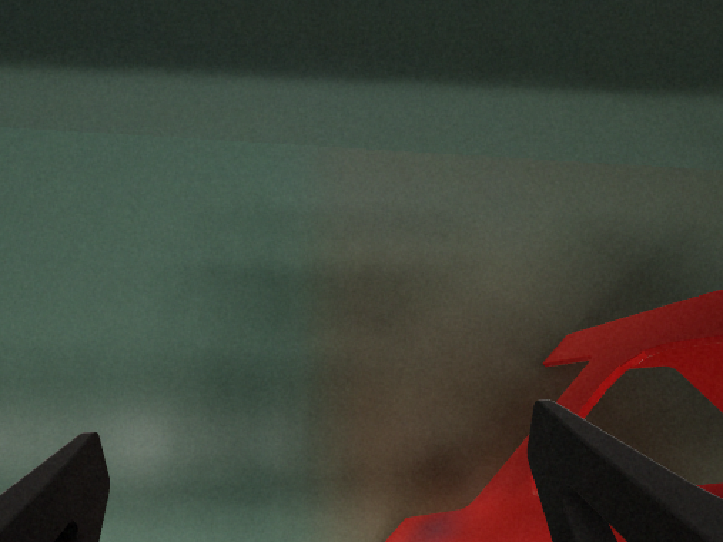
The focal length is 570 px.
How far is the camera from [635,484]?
7.9 centimetres

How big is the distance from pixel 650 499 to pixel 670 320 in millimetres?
534

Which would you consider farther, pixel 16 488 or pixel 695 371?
pixel 695 371

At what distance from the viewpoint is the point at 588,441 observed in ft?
0.299

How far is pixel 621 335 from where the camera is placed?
2.005 ft

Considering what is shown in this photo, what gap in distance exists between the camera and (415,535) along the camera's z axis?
570mm

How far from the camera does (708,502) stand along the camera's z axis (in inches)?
2.93

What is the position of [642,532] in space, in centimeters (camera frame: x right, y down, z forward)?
(3.6, 3.3, 7.9)

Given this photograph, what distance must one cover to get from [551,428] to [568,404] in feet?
1.626

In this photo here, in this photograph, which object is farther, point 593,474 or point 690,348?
point 690,348

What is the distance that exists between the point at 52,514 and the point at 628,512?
8.3 cm

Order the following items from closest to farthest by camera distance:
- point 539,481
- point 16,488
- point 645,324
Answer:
point 16,488 → point 539,481 → point 645,324

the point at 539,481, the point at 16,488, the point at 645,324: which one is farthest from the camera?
the point at 645,324

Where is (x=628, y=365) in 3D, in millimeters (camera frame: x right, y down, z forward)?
(242, 84, 545)

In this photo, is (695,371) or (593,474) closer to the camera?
(593,474)

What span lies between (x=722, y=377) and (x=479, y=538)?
1.005 feet

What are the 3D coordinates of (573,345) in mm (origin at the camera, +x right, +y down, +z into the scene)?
(249, 86, 699)

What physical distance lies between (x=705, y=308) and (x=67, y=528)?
1.782 ft

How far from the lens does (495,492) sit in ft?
1.696

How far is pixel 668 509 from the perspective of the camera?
73 mm

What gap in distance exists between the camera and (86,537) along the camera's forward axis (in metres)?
0.099

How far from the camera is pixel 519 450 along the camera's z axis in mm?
556
